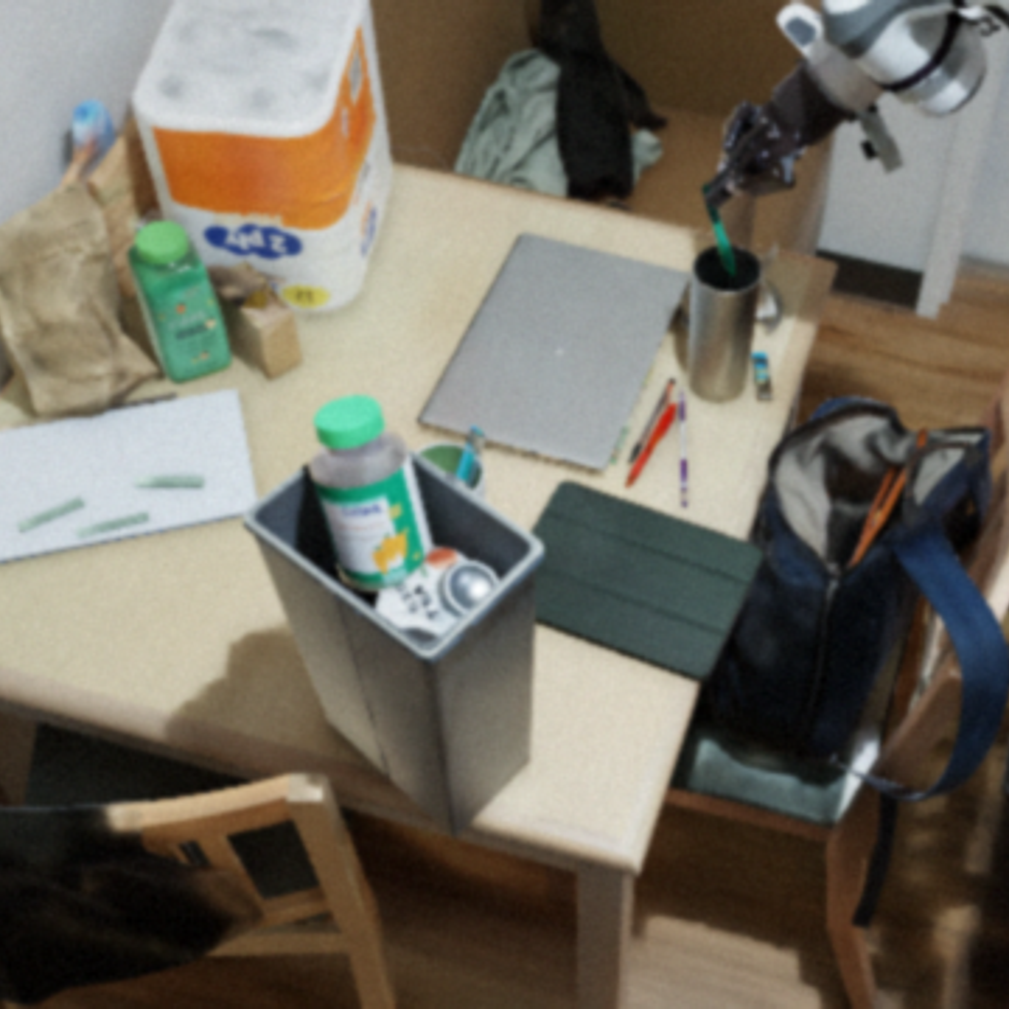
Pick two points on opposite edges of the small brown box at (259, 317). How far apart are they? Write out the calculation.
True size ≈ 14.3 cm
Endpoints: (242, 263), (280, 378)
Apparent size = sqrt((280 - 242)^2 + (378 - 263)^2) = 121 px
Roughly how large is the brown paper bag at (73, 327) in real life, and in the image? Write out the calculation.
True size ≈ 23.9 cm
Endpoints: (21, 210), (109, 406)
Apparent size = sqrt((109 - 21)^2 + (406 - 210)^2) = 215 px
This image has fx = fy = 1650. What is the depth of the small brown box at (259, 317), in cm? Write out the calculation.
Depth = focal length * true size / apparent size = 1650 * 14.3 / 121 = 195.0 cm
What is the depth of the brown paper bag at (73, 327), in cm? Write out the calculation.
Depth = focal length * true size / apparent size = 1650 * 23.9 / 215 = 183.4 cm
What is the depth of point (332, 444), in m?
1.387
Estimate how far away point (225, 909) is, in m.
1.716
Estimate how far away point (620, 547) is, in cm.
183.8
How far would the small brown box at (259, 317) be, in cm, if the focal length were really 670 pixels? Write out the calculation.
Depth = focal length * true size / apparent size = 670 * 14.3 / 121 = 79.2 cm
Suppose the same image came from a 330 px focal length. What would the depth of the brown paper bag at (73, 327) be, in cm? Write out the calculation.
Depth = focal length * true size / apparent size = 330 * 23.9 / 215 = 36.7 cm
